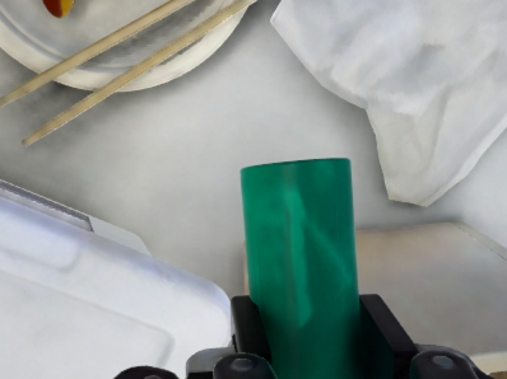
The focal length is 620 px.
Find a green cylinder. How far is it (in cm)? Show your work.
Position in the image: (319, 237)
Opposite edges: (248, 284), (357, 276)
Apparent span = √((357 - 248)² + (284 - 276)²) = 109 px
True span ≈ 2.8 cm
Distance = focal length · true span / apparent span = 620 · 2.8 / 109 = 15.9 cm
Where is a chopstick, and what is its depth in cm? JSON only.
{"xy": [185, 37], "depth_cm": 29.7}
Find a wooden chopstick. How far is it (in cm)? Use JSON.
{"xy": [167, 6], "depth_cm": 29.0}
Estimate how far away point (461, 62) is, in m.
0.31
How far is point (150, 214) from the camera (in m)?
0.35
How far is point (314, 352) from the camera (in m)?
0.15
